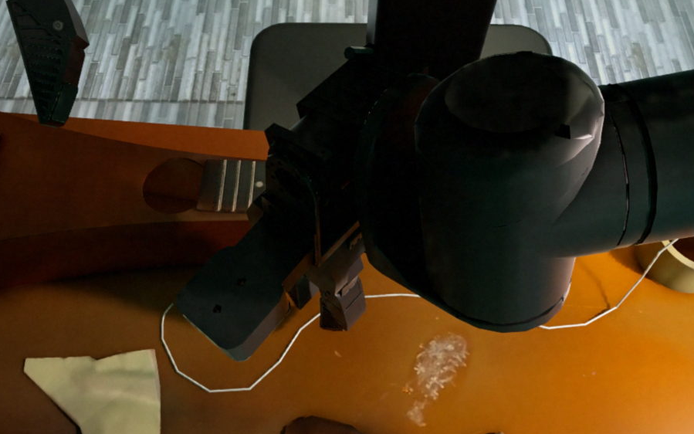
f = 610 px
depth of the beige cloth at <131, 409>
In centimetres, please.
52.9 cm.
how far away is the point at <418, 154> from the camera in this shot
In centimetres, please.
25.7 cm.
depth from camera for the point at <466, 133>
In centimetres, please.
24.1 cm.
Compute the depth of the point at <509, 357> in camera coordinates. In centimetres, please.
56.3 cm.
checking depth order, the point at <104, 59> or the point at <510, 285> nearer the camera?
The point at <510, 285>.
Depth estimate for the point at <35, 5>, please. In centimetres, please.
31.0 cm.
